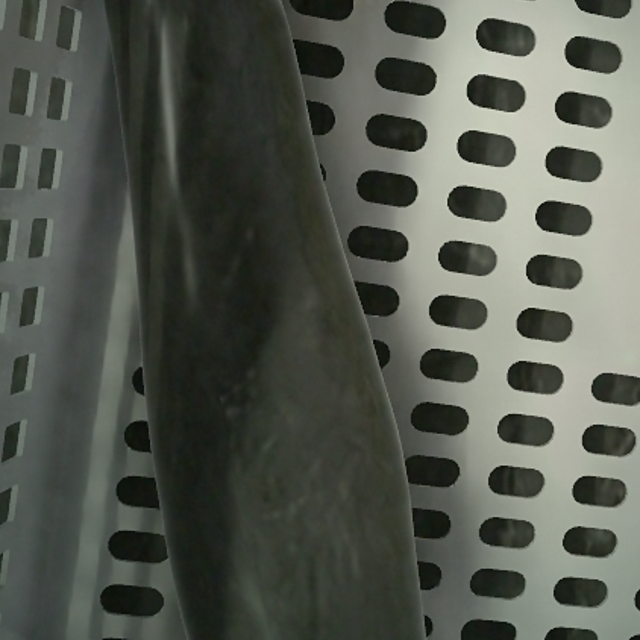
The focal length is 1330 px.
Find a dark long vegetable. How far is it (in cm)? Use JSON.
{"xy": [270, 395], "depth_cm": 19.7}
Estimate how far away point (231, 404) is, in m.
0.20
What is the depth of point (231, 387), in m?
0.20
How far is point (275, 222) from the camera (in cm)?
19.9
